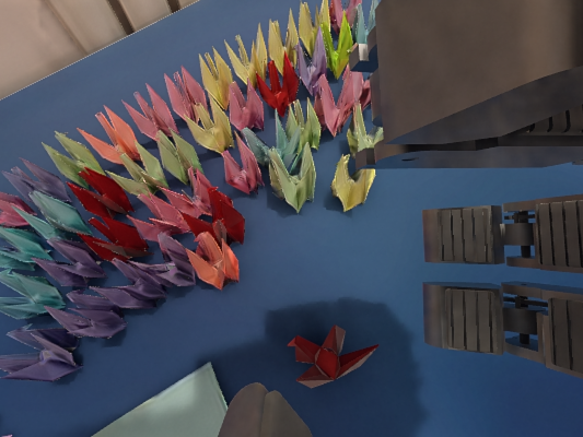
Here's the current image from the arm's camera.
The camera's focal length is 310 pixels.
Q: Depth comparison between pixel (137, 177) and pixel (310, 85): which is farther?
A: pixel (310, 85)
Q: Depth comparison between pixel (21, 377) and pixel (327, 202): which is farther?
A: pixel (327, 202)
Q: what is distance of pixel (77, 353) to the camera
Use cm. Digits only.
A: 26.6
Q: Range to pixel (305, 335)? Use cm. Digits only.
A: 26.6
Q: Pixel (21, 377) to pixel (310, 85), how far? Use cm. Digits only.
A: 37.3
Q: What distance is pixel (253, 174) from the camera at? Use cm. Digits only.
A: 28.6
